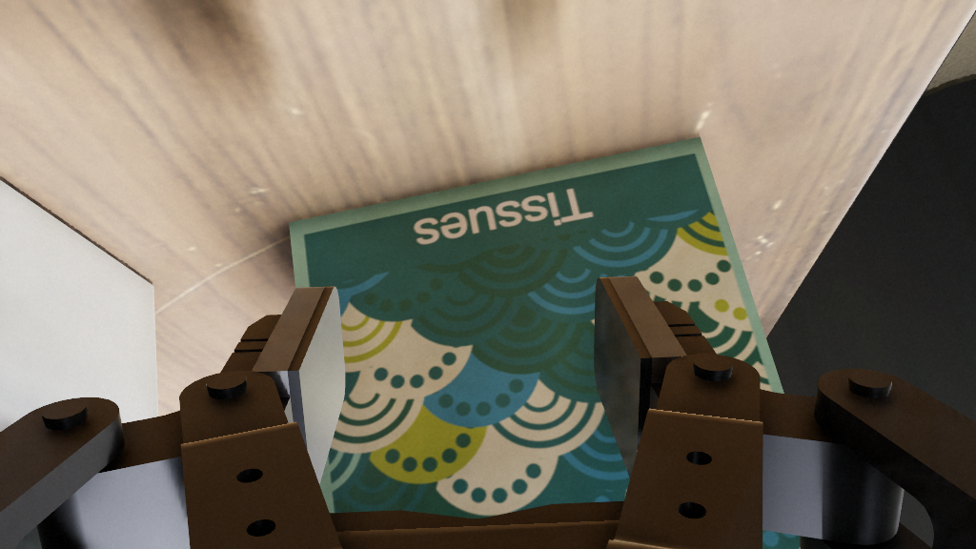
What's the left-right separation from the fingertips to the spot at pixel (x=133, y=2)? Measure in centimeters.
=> 5.8 left
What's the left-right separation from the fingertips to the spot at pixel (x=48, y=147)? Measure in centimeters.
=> 8.8 left
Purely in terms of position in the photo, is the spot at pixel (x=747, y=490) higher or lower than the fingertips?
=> lower
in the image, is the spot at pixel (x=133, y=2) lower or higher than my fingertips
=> higher
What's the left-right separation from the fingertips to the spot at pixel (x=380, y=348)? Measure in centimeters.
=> 2.1 left
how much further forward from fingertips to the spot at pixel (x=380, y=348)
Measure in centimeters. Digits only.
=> 5.4
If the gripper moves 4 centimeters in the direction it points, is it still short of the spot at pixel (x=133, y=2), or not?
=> no
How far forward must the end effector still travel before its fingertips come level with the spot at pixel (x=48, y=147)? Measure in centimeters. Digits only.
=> 4.4
